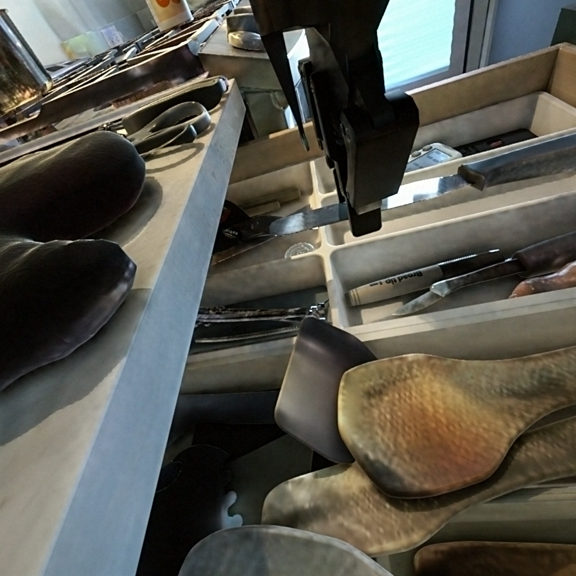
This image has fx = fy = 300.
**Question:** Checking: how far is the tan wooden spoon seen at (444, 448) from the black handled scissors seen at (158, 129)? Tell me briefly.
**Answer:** Roughly 33.0 centimetres.

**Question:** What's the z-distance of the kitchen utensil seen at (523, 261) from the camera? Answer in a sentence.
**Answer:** I'd say 24.0 centimetres.

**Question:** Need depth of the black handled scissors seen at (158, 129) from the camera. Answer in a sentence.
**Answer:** I'd say 27.7 centimetres.

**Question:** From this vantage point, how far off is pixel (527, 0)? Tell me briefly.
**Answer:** Maybe 119.0 centimetres.

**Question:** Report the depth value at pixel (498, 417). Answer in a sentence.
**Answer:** The depth is 15.3 centimetres.

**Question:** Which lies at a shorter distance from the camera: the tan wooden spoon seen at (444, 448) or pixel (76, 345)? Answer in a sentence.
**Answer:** Pixel (76, 345) is the nearer one.

